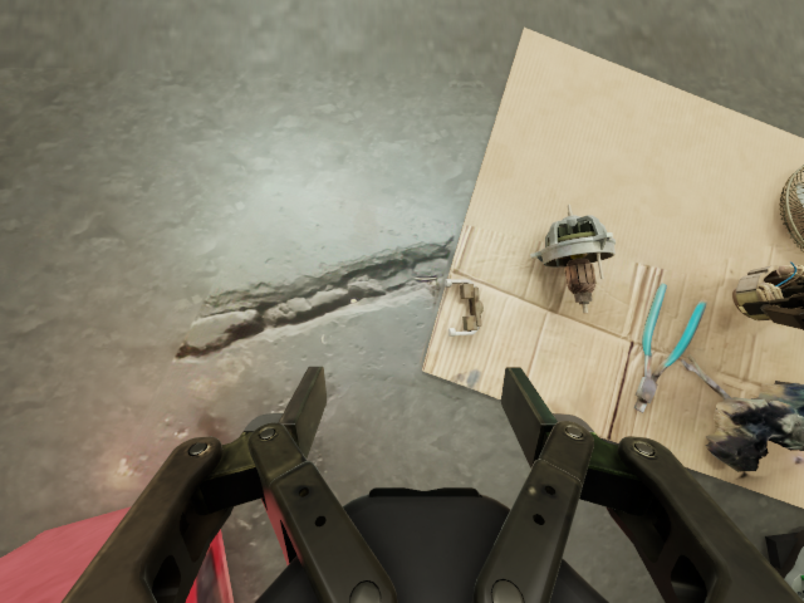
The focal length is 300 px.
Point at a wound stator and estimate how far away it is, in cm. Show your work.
Position in the image: (770, 280)
Endpoints: (749, 271), (782, 297)
Apparent size = √((782 − 749)² + (297 − 271)²) = 42 px
Actual size ≈ 6.9 cm
Depth = focal length × actual size ÷ apparent size = 300 × 6.9 ÷ 42 = 49.3 cm
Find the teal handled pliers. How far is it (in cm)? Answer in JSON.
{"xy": [642, 401], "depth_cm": 52.9}
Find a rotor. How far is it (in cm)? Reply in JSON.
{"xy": [572, 236], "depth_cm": 47.1}
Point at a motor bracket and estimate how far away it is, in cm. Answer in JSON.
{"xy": [469, 322], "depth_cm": 50.8}
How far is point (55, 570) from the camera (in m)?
0.32
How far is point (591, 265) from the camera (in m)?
0.48
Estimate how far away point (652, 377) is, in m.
0.54
